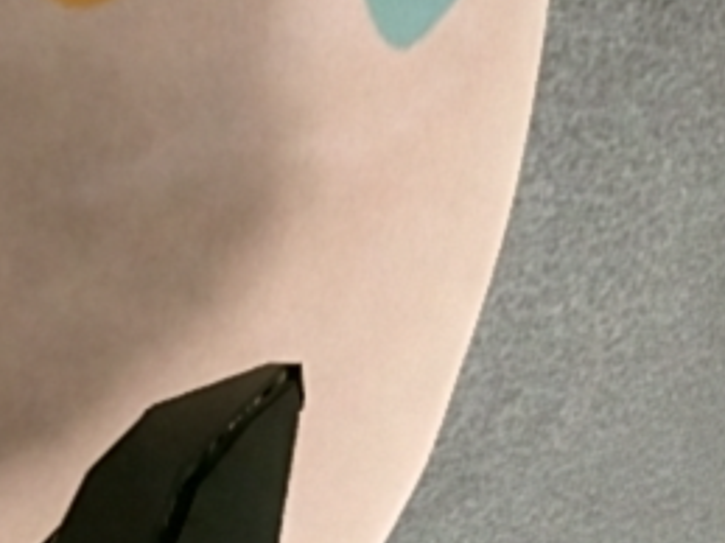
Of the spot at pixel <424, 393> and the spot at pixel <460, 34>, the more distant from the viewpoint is the spot at pixel <424, 393>.
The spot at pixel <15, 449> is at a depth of 12.2 cm.
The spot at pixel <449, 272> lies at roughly 20.4 cm from the camera.
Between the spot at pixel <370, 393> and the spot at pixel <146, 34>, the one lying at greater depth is the spot at pixel <370, 393>.
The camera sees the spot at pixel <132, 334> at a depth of 12.9 cm.
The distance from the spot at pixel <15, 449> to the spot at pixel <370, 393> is 7.8 cm.
